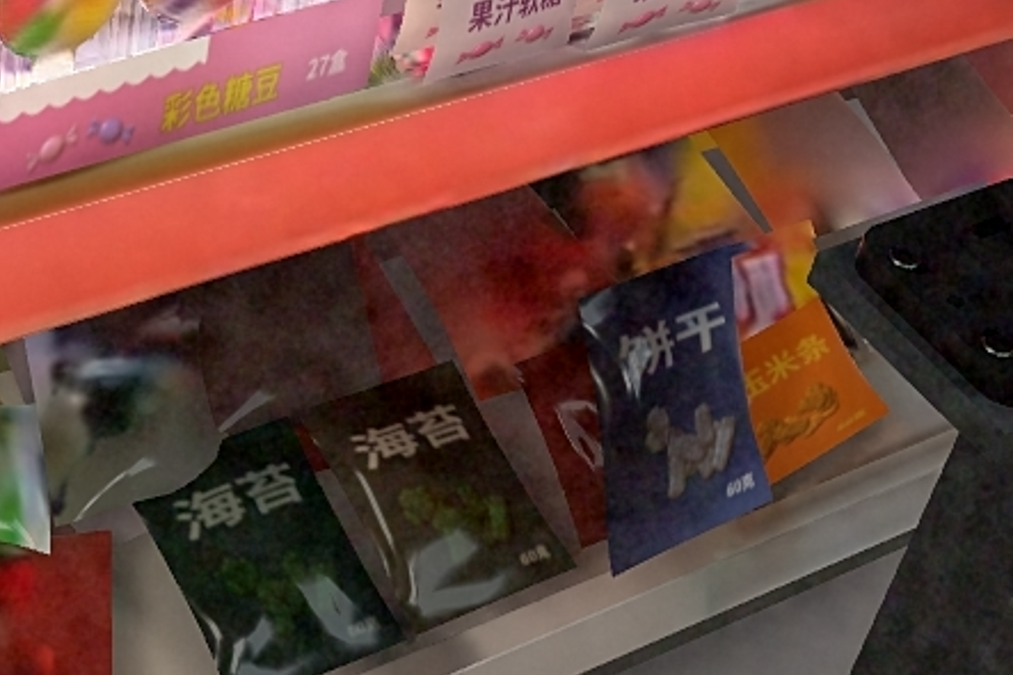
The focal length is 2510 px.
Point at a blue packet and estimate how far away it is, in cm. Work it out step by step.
Pixel: (668, 429)
Endpoints: (613, 286), (705, 530)
Size in the image = sqrt((705 - 613)^2 + (530 - 286)^2) = 261 px
Physical size: about 13.5 cm
Depth = focal length * physical size / size in the image = 2510 * 13.5 / 261 = 129.8 cm
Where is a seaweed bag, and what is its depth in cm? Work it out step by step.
Pixel: (257, 536)
Endpoints: (213, 460), (320, 674)
Size in the image = sqrt((320 - 213)^2 + (674 - 460)^2) = 239 px
Physical size: about 12.3 cm
Depth = focal length * physical size / size in the image = 2510 * 12.3 / 239 = 129.2 cm
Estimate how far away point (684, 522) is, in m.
1.30
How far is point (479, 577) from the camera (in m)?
1.31
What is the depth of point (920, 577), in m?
0.86
